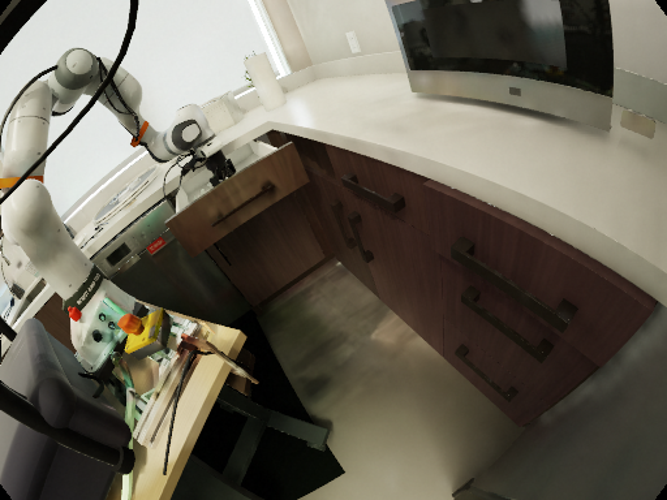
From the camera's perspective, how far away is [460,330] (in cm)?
67.4

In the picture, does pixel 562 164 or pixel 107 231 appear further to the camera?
pixel 107 231

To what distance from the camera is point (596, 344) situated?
0.248 metres

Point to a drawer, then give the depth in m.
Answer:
(500, 263), 0.371 m

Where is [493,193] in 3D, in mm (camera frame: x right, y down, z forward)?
(216, -77, 333)

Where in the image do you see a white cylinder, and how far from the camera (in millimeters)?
[266, 91], 1109 millimeters

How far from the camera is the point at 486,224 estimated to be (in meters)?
0.356

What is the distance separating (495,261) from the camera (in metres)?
0.379

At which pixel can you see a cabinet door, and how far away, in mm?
(392, 255), 796 mm

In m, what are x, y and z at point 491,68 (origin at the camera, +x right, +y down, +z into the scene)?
(0.314, -0.360, 0.412)

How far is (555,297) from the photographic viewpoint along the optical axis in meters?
0.295

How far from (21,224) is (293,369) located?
3.763 ft

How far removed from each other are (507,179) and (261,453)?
48.00 inches

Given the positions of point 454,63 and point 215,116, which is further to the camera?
point 215,116

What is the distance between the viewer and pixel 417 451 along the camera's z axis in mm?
773

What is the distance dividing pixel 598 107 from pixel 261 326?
1.560m

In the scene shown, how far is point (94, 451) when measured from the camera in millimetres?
244

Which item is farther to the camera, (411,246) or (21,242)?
(411,246)

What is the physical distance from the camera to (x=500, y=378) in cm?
60.1

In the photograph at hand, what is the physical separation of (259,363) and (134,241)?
0.798 metres
